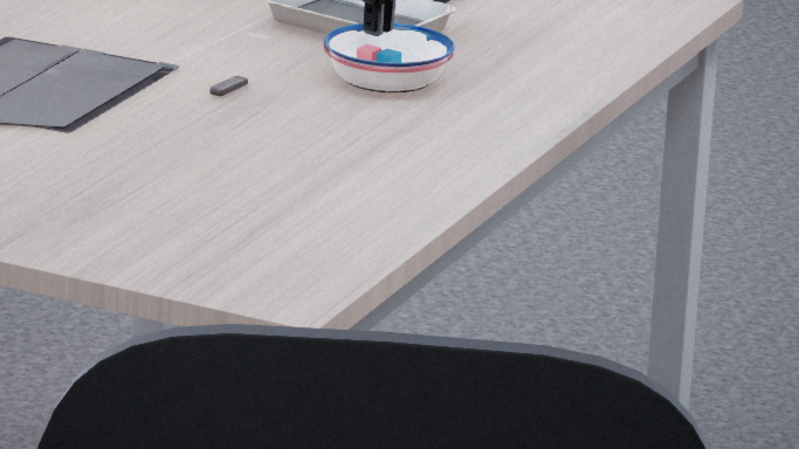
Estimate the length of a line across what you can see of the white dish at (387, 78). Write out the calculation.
Real span ≈ 11.6 cm
Opposite edges: (334, 67), (440, 73)
Apparent span = √((440 − 334)² + (73 − 67)²) = 106 px
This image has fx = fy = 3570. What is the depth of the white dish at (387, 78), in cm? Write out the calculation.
Distance = focal length × real span / apparent span = 3570 × 11.6 / 106 = 390.7 cm
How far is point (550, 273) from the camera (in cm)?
542.0
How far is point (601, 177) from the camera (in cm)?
583.7
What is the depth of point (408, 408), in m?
2.266
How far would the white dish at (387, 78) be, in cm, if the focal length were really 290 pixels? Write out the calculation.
Distance = focal length × real span / apparent span = 290 × 11.6 / 106 = 31.7 cm
